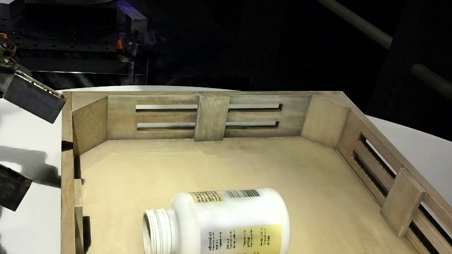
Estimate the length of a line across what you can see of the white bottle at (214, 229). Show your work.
Physical size ≈ 10.4 cm
Opposite edges: (142, 237), (290, 222)
Size in pixels = √((290 - 142)² + (237 - 222)²) = 149 px
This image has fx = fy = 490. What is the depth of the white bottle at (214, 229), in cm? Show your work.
Distance = focal length × physical size / size in pixels = 490 × 10.4 / 149 = 34.2 cm
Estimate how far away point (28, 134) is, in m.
0.47
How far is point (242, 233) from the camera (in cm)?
32.1
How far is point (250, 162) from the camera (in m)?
0.47
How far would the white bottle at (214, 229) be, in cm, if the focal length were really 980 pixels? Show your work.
Distance = focal length × physical size / size in pixels = 980 × 10.4 / 149 = 68.4 cm
